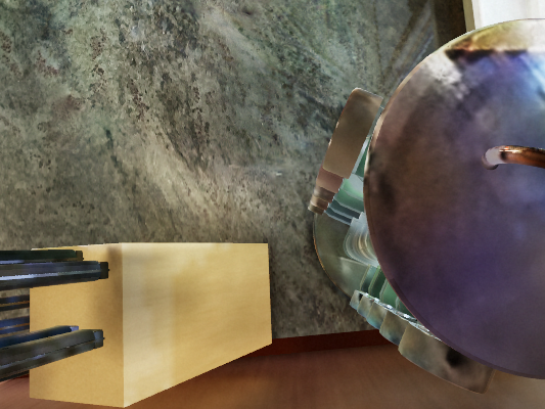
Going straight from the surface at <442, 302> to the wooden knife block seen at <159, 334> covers 0.223 m.
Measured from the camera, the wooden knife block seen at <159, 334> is 0.353 m away.
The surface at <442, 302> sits 0.204 m from the camera.
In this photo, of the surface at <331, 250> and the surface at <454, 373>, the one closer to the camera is the surface at <454, 373>.
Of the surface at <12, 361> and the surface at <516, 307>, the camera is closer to the surface at <516, 307>.
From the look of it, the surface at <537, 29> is 0.215 m from the camera.
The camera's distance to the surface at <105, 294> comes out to 0.330 m.
